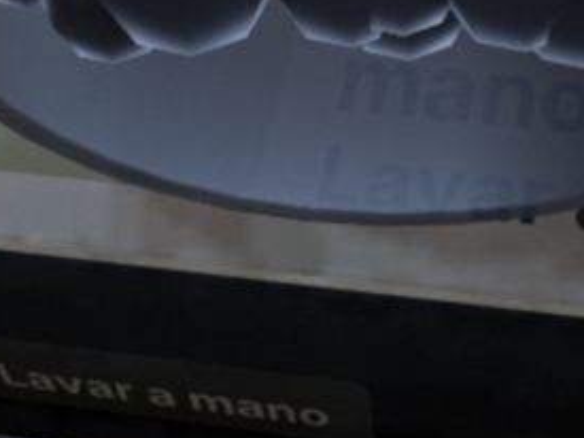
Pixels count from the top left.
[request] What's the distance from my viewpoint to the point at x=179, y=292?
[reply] approximately 12.5 centimetres
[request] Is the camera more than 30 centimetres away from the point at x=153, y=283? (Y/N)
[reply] N
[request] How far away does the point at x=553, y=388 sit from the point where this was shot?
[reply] approximately 12.7 centimetres
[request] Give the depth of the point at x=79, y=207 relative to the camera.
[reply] approximately 12.6 centimetres
